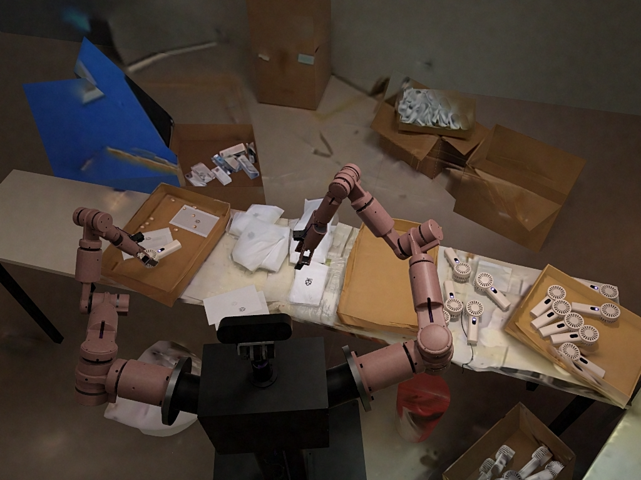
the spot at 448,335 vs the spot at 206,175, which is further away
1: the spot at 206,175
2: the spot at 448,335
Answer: 1
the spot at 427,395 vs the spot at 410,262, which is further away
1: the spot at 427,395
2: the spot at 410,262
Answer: 1
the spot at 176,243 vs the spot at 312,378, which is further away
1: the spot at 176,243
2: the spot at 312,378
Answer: 1
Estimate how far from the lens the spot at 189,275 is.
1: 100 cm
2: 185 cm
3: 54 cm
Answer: 2
